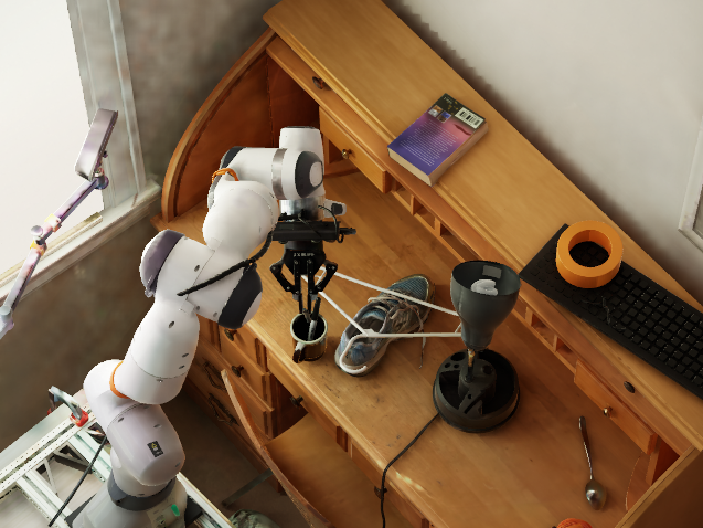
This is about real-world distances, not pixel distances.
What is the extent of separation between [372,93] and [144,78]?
448 millimetres

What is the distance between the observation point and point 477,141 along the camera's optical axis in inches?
176.19

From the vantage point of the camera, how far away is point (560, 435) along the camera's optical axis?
181.71 inches

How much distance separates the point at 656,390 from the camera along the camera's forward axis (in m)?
4.187

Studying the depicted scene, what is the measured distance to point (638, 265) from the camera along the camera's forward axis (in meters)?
4.324

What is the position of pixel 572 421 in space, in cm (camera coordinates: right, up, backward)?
(43.4, -30.9, -463.2)

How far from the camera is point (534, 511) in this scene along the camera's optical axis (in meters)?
4.530

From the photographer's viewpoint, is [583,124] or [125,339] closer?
[583,124]

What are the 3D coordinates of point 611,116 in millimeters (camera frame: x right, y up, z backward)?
(468, 264, -4231)

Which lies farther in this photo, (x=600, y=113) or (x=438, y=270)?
(x=438, y=270)

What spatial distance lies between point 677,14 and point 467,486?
114.1cm

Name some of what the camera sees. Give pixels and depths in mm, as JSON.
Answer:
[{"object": "orange tape roll", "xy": [574, 272], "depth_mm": 4241}, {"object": "white clothes hanger", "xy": [372, 334], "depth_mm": 4622}, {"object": "silver spoon", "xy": [597, 495], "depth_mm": 4523}, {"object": "purple paperback book", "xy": [466, 127], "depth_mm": 4462}, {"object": "desk lamp", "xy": [476, 404], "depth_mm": 4572}]

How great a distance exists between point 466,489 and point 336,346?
408 mm

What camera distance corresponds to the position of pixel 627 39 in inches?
158.47

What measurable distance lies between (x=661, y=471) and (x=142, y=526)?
99.2 cm

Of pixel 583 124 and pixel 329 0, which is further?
pixel 329 0

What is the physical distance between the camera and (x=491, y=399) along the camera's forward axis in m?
4.634

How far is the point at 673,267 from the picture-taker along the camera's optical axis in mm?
4377
